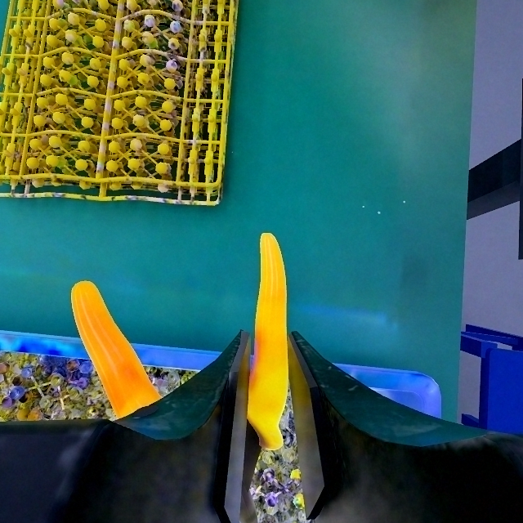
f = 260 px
Q1. The plastic runner at x=172, y=201 on the left side of the tool? Write 1 for yes and 0 for no.
A1. 1

Q2. Going 0.27 metres along the direction the fingers point: short of the plastic runner at x=172, y=201 still? Write 1 for yes and 0 for no.
A2. 0

